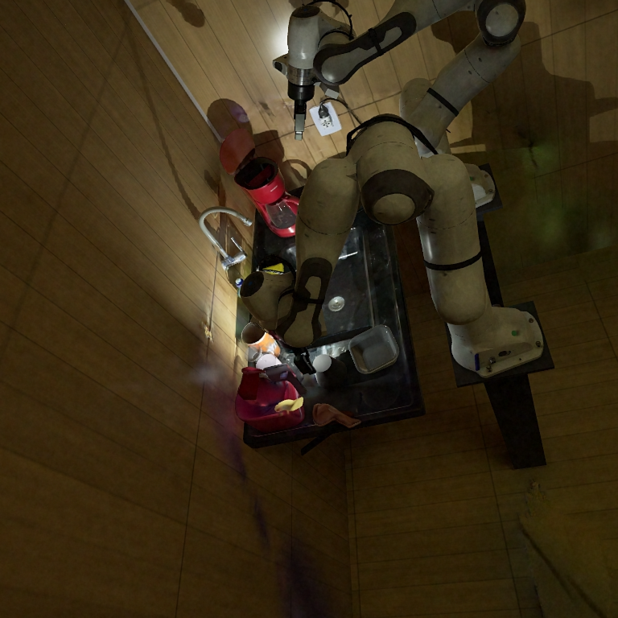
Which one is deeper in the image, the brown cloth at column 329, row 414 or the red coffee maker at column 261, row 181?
the red coffee maker
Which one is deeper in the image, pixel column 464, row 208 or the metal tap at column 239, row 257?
the metal tap at column 239, row 257
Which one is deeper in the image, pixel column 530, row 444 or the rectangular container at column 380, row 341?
pixel column 530, row 444
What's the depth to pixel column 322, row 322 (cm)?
129 cm
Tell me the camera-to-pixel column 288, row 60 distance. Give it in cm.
141 cm
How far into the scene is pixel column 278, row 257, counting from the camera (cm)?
123 cm
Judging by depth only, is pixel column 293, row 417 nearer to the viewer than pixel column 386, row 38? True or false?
false
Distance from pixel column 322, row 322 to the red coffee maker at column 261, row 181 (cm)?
76 cm
